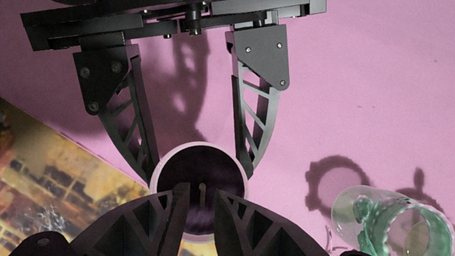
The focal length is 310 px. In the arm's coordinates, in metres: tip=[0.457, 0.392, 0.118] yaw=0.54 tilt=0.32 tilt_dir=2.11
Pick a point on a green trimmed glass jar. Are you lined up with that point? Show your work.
Green trimmed glass jar: at (389, 233)
Where the gripper would land: (201, 202)
Gap right in the picture ≈ 0.161 m
Gap up in the picture ≈ -0.042 m
Picture right, in the arm's axes = (cos(yaw), sin(yaw)) = (cos(0.54), sin(0.54)) = (0.858, 0.514)
Picture up, in the arm's axes = (-sin(yaw), cos(yaw)) = (-0.514, 0.858)
Move = gap right × picture right + gap up × picture up = 0.161 × (0.858, 0.514) + (-0.042) × (-0.514, 0.858) = (0.160, 0.047) m
New position = tip + move = (0.457, 0.392) + (0.160, 0.047) = (0.617, 0.439) m
Length of the move = √(0.160² + 0.047²) = 0.167 m
Lined up (within 0.02 m)? 0.167 ≥ 0.02, so no
